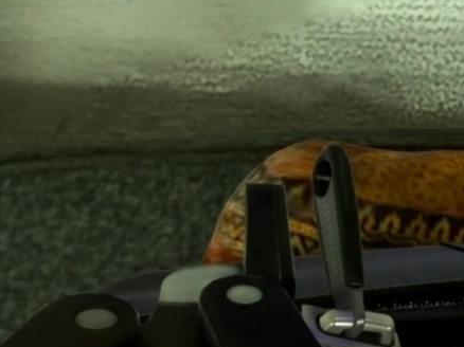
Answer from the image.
From the end effector's own viewpoint, up or down to point at the spot at pixel (458, 326)? Tell me briefly.
Answer:
Should be down.
In the direction the gripper is pointing, how far off is the spot at pixel (404, 171)? Answer in cm. Round it. Tell me briefly.
Answer:
Looks like 23 cm.
What is the Euclidean distance from the gripper fingertips to the spot at pixel (183, 224)? Answer in cm. Round it. Answer in a sentence.
Answer:
I estimate 38 cm.
What distance is the spot at pixel (458, 326) from the camera at? Answer in cm. Round it. Answer in a sentence.
Answer:
That's 20 cm.
How big is the sideways gap from the hand to the spot at pixel (404, 171), and which way? Answer in cm. Round it. Tell me briefly.
Answer:
4 cm right or so.
gripper has to go left to reach the spot at pixel (458, 326)? Write 1 for yes and 0 for no.
Answer:
0
